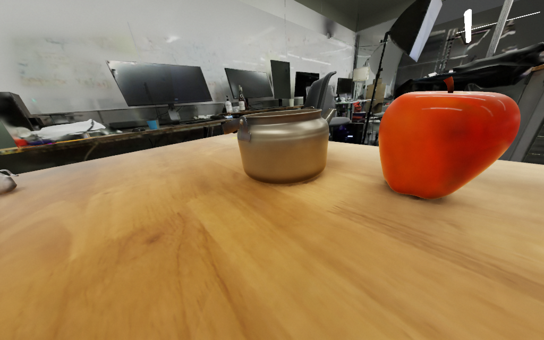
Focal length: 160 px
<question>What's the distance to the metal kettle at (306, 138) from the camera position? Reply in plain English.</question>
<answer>From the lens, the metal kettle at (306, 138) is about 15.5 centimeters away.</answer>
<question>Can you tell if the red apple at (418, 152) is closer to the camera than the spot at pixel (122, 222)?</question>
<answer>Yes.</answer>
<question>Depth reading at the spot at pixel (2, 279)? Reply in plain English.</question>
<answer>The camera is separated from the spot at pixel (2, 279) by 9.6 centimeters.</answer>
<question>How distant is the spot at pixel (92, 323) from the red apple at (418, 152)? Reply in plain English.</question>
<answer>distance from the red apple at (418, 152) to the spot at pixel (92, 323) is roughly 20.4 centimeters</answer>
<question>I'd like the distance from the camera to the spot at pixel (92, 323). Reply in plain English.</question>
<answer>From the lens, the spot at pixel (92, 323) is about 7.1 centimeters away.</answer>
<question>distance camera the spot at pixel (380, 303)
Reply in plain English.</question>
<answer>Along the camera's viewing axis, the spot at pixel (380, 303) is 7.0 centimeters out.</answer>
